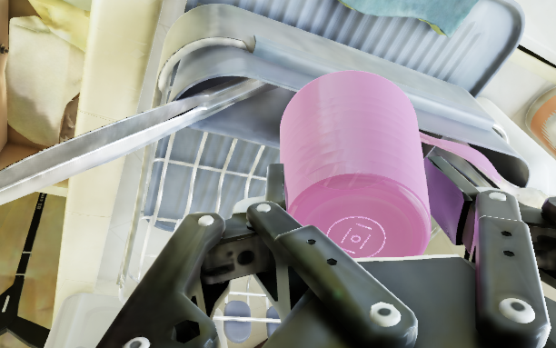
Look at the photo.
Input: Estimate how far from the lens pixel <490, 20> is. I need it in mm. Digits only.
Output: 341
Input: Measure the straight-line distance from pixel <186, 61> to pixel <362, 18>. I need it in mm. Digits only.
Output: 162
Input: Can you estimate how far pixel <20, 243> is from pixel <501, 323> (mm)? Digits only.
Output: 1511
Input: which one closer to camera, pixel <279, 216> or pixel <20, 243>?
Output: pixel <279, 216>
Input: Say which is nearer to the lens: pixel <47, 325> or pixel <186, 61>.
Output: pixel <186, 61>
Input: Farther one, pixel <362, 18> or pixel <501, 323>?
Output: pixel <362, 18>
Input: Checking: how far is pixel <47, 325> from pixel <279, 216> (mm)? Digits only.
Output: 1297
